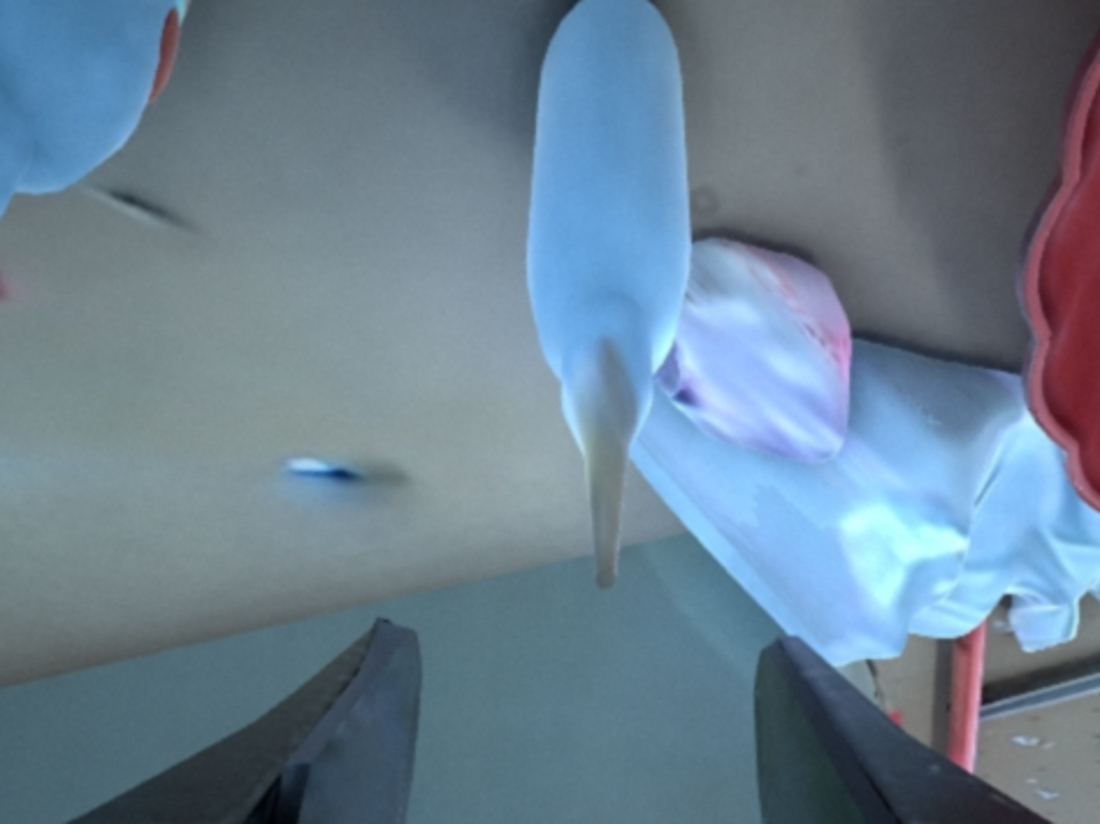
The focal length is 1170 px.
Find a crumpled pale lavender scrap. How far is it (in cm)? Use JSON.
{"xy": [739, 351], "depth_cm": 24.1}
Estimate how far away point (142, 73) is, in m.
0.158
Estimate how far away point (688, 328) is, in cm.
24.2
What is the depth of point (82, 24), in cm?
14.5
